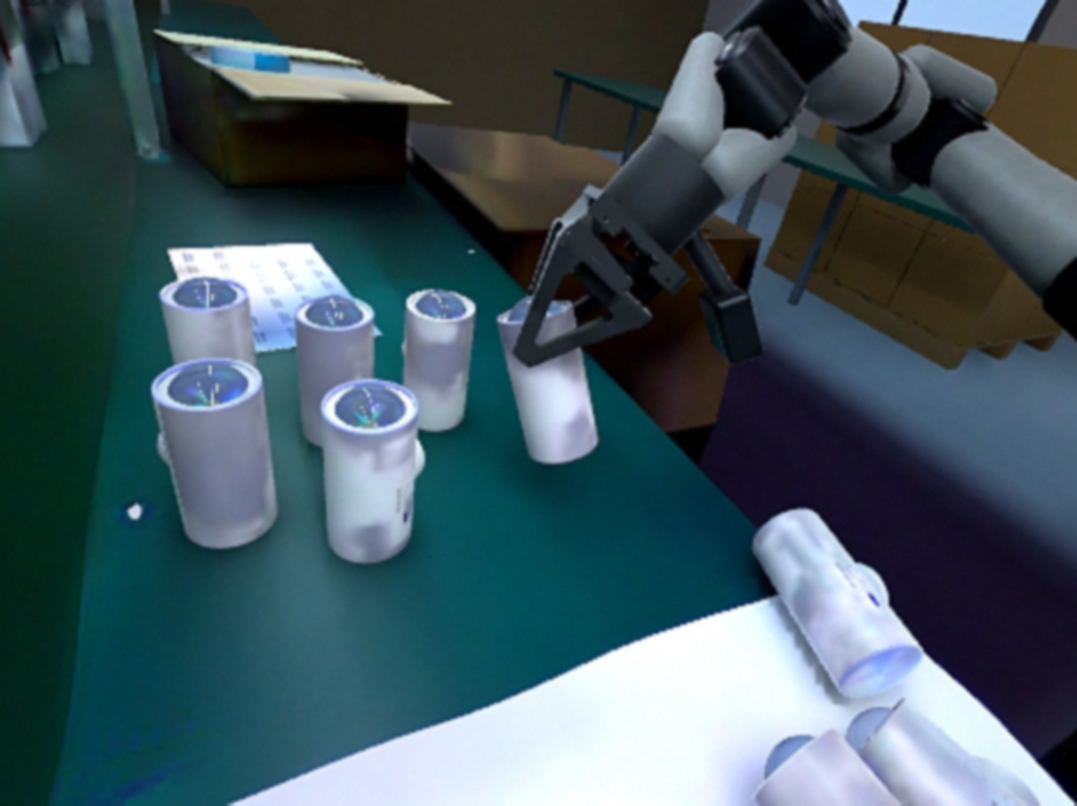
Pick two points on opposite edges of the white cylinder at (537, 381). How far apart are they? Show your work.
Actual size ~ 4.7 cm
Endpoints: (512, 387), (585, 370)
Size in the image = sqrt((585 - 512)**2 + (387 - 370)**2) = 75 px
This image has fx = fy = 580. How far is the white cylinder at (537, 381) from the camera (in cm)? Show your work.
Distance = focal length * actual size / size in the image = 580 * 4.7 / 75 = 36.3 cm
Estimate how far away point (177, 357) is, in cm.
36.6
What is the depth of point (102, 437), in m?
0.378
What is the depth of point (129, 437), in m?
0.382
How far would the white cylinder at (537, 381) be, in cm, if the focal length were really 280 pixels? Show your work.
Distance = focal length * actual size / size in the image = 280 * 4.7 / 75 = 17.5 cm
